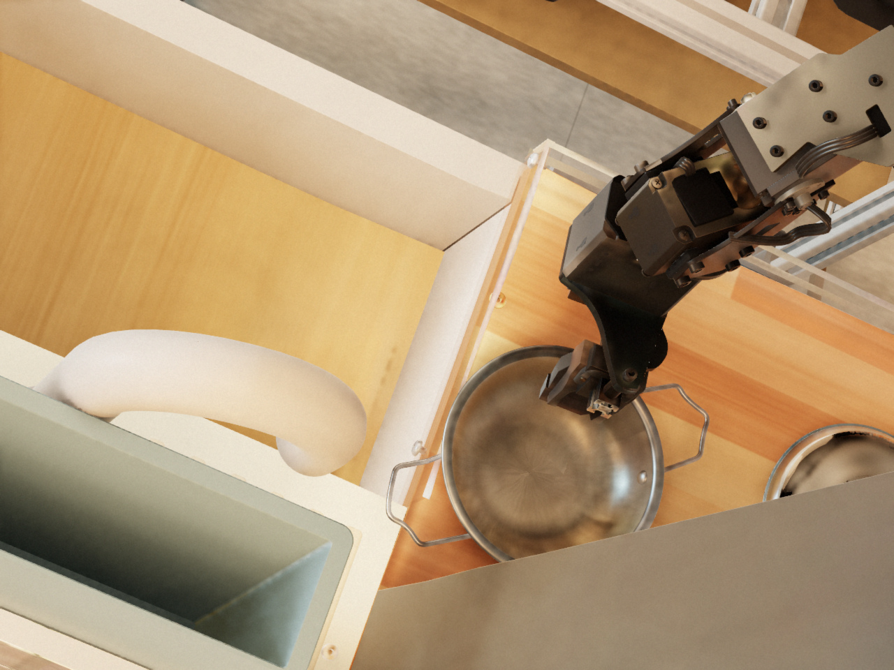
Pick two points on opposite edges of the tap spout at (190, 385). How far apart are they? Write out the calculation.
Actual span ≈ 10.1 cm
Opposite edges: (69, 353), (365, 433)
Span in pixels = √((365 − 69)² + (433 − 353)²) = 307 px
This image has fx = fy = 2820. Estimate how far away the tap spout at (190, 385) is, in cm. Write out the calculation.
Distance = focal length × actual span / span in pixels = 2820 × 10.1 / 307 = 92.8 cm
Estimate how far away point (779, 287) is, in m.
1.225
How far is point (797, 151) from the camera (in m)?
0.993
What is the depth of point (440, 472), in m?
1.154
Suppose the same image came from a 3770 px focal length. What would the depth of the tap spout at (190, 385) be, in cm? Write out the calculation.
Distance = focal length × actual span / span in pixels = 3770 × 10.1 / 307 = 124.0 cm
